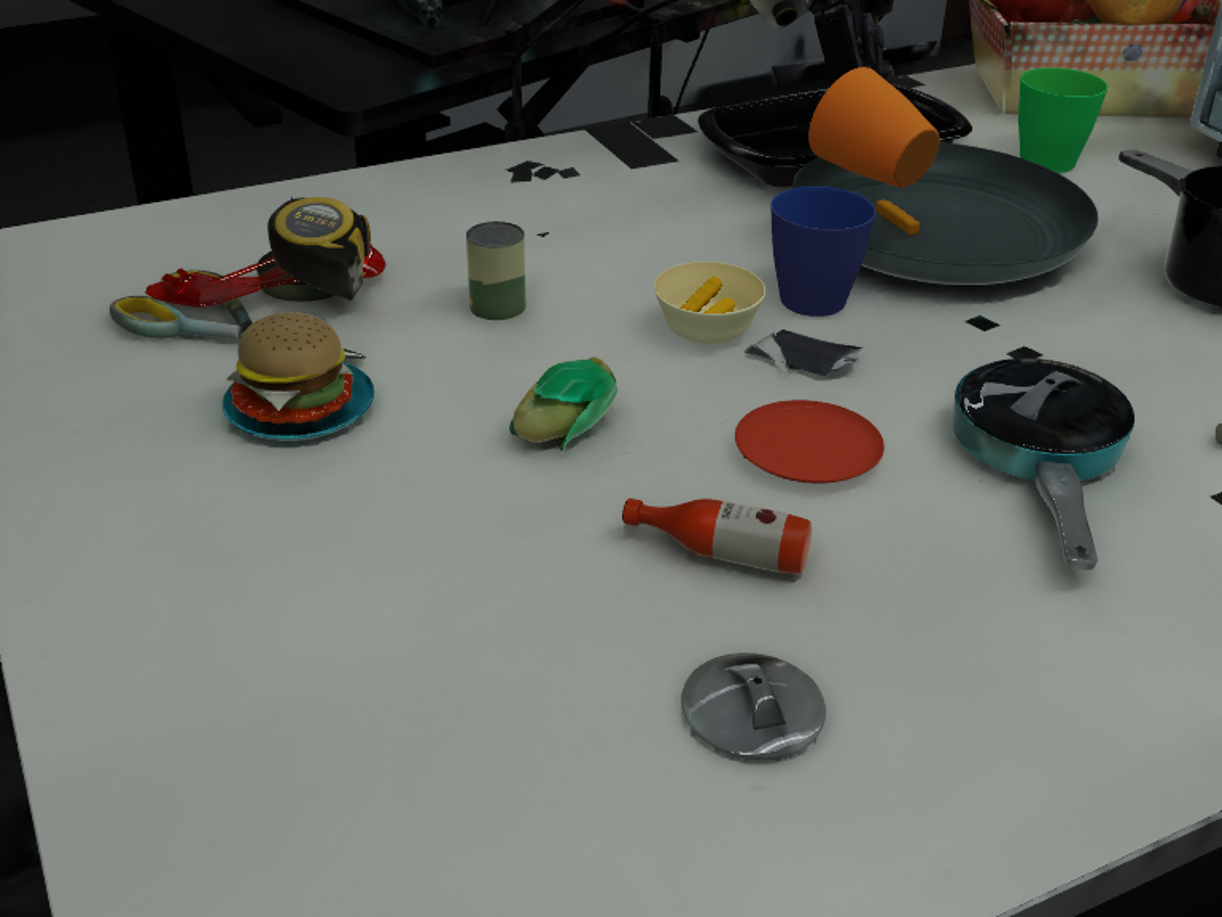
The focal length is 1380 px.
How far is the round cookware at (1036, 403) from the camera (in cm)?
85.8
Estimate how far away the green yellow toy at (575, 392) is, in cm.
93.7
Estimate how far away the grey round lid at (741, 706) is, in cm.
70.9
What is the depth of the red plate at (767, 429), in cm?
90.4
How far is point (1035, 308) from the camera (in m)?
1.071
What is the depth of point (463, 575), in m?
0.793
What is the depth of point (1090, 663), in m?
0.741
